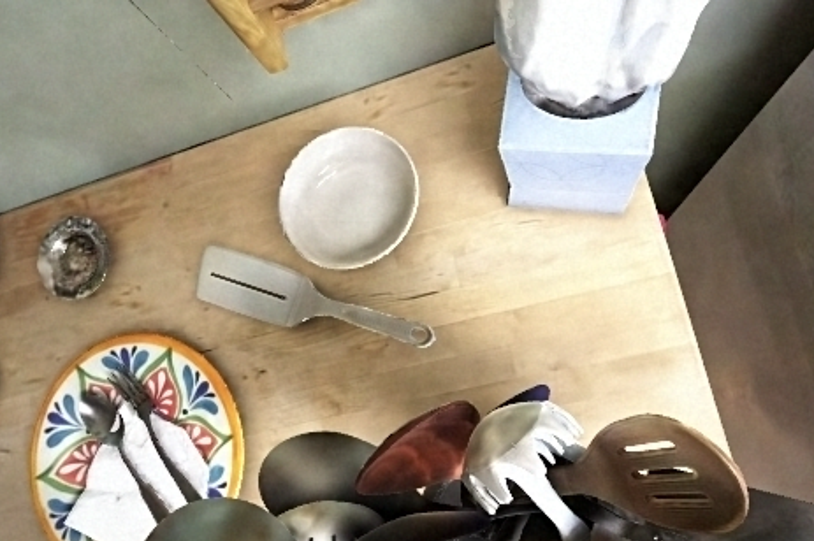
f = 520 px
How wide should I open the fingers to get around the white bowl at pixel (343, 190)? Answer in a sentence.
Answer:
Edge to edge, the white bowl at pixel (343, 190) spans 14 cm.
Distance from the white bowl at pixel (343, 190) to the reddish-brown spoon at pixel (424, 450)? Answer in a sentence.
Answer:
The segment joining the reddish-brown spoon at pixel (424, 450) and the white bowl at pixel (343, 190) has a length of 37 cm.
Which one is closer up, the light blue tissue box at pixel (586, 164) or the patterned plate at pixel (71, 448)? Answer in a sentence.
Answer:
Out of the light blue tissue box at pixel (586, 164) and the patterned plate at pixel (71, 448), closest to the camera is the light blue tissue box.
How far away from the viewer does the reddish-brown spoon at pixel (424, 450) sit? Answer in a sentence.
Answer:
The estimated depth of the reddish-brown spoon at pixel (424, 450) from the camera is 26 cm.
how far away is the white bowl at pixel (343, 190) from the camera in this shot
Answer in a sentence.
Answer:
The camera sees the white bowl at pixel (343, 190) at a depth of 56 cm.
